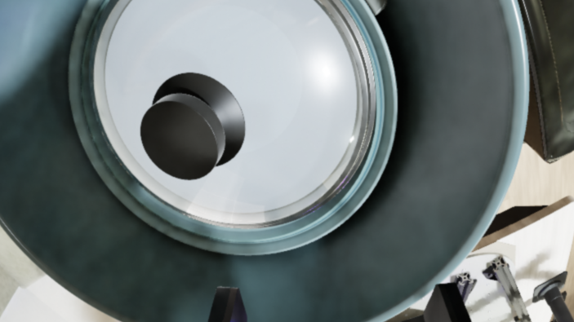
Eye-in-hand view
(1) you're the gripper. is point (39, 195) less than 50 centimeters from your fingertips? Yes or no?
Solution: yes
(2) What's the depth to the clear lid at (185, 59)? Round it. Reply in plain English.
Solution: From where the picture was taken, the clear lid at (185, 59) is about 14 centimeters away.
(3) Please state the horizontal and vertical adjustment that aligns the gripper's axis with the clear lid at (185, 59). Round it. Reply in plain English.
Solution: The alignment correction needed for the clear lid at (185, 59) in gripper coordinates is 7 centimeters left and 7 centimeters up.
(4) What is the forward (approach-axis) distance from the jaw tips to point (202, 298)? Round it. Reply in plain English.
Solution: Only counting the approach direction, point (202, 298) is forward of the fingertip plane by 6 centimeters.
